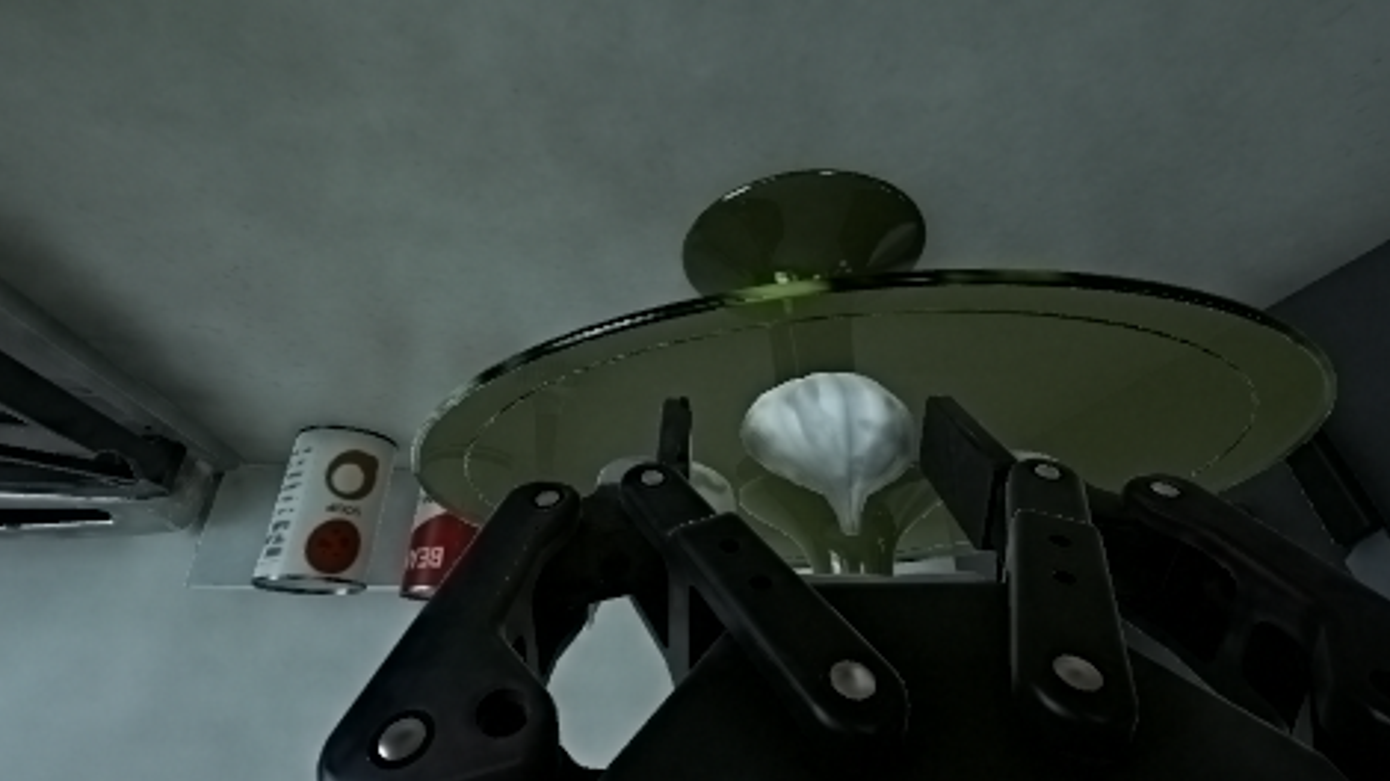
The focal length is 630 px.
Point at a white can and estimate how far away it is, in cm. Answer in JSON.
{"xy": [314, 551], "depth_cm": 44.3}
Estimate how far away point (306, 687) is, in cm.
50.3
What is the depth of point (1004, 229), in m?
0.293
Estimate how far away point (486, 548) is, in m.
0.099
